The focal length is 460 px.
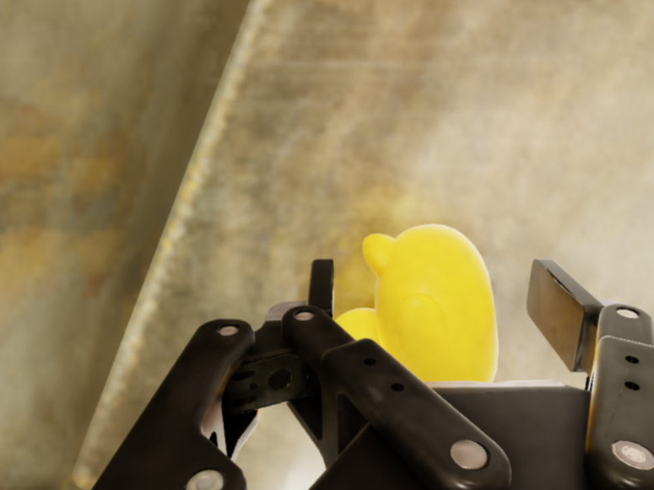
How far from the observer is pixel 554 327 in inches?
5.62

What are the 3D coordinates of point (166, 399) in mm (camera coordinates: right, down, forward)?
(-30, 29, 90)

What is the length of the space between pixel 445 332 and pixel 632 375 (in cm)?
5.9

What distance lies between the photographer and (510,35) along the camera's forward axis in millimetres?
178

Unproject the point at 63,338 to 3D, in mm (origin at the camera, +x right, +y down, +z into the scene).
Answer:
(-78, 28, 142)

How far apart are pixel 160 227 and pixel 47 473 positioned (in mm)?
99

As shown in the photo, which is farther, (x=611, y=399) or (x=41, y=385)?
(x=41, y=385)

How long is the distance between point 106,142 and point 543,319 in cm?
14.2

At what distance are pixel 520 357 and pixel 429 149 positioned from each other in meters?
0.098

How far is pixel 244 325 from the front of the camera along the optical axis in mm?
114

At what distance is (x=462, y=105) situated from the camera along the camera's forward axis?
0.183 metres

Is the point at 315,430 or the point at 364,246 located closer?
the point at 315,430

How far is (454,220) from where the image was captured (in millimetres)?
190

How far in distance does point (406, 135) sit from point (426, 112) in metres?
0.012

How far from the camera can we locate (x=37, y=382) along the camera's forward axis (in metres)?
0.138

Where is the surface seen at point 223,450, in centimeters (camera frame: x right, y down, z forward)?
(-2.2, 4.3, 10.0)

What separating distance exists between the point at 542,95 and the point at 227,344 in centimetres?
15.7

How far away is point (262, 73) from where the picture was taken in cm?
18.3

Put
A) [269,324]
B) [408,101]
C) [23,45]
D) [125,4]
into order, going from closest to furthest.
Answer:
[23,45] < [125,4] < [269,324] < [408,101]

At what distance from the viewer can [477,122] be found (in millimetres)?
183

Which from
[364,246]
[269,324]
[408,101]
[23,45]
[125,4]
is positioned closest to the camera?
[23,45]

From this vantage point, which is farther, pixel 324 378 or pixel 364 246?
pixel 364 246

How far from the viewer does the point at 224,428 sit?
4.50 inches
